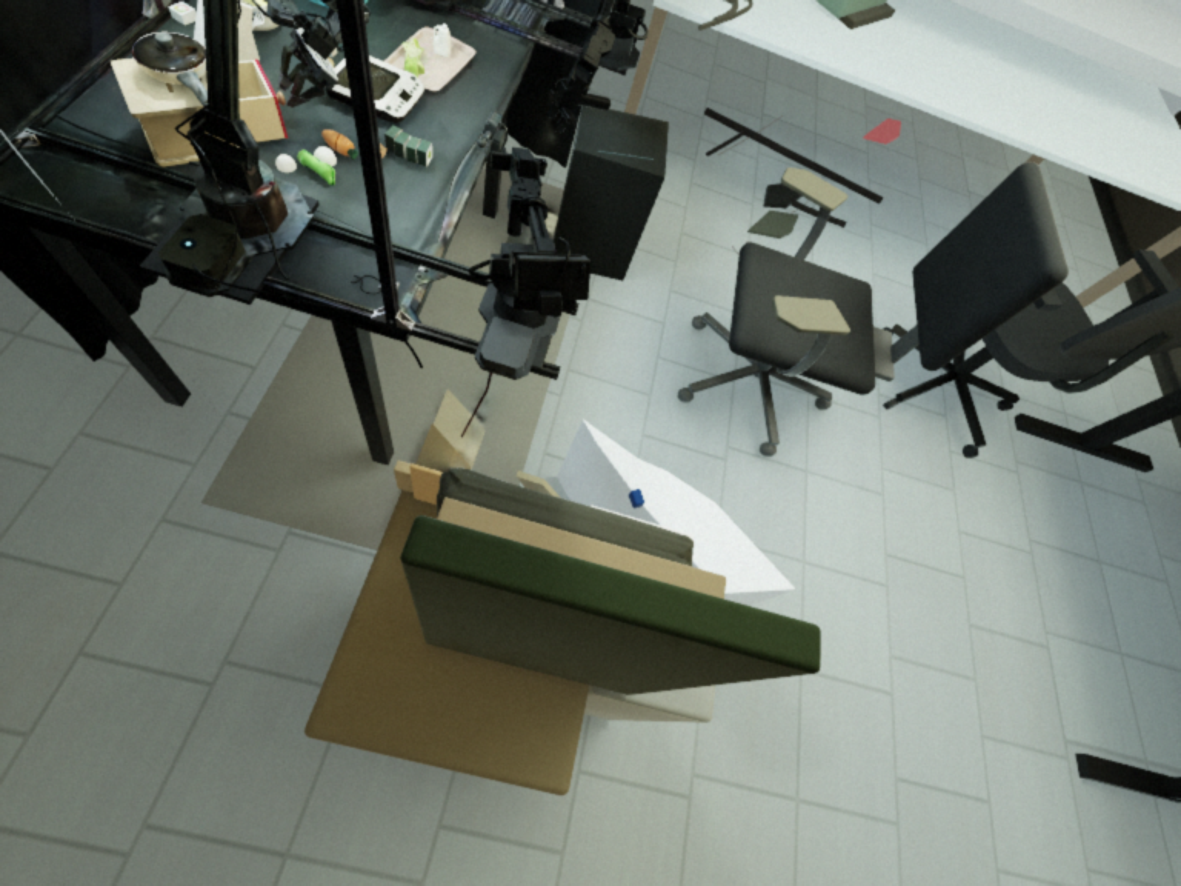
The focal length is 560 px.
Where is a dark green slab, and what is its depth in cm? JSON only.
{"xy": [618, 622], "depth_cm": 44.0}
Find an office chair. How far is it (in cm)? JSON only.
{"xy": [1012, 259], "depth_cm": 138.2}
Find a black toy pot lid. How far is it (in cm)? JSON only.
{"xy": [154, 45], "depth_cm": 99.9}
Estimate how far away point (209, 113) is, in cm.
88.9
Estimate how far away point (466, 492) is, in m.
0.682
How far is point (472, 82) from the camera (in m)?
1.388
